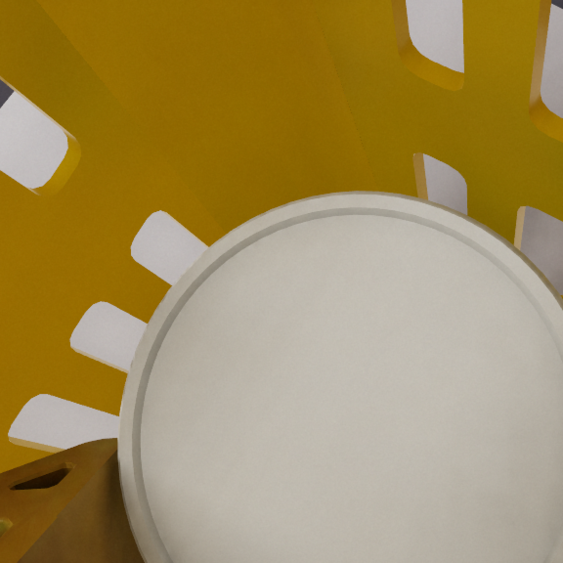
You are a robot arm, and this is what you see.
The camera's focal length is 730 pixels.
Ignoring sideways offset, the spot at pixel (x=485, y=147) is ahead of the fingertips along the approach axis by 1.6cm.
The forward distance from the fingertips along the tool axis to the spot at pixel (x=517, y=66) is 0.6cm.
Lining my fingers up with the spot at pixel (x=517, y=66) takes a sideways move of 1.0cm to the right.
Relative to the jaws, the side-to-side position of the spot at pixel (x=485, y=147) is 1.0cm to the right.
